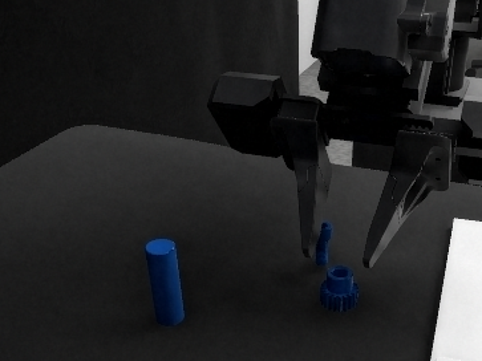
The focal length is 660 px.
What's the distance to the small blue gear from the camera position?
Looks like 388 millimetres.
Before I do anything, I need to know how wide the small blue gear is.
About 22 millimetres, judging by the image.
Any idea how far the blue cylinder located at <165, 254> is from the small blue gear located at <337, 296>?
Roughly 102 millimetres.
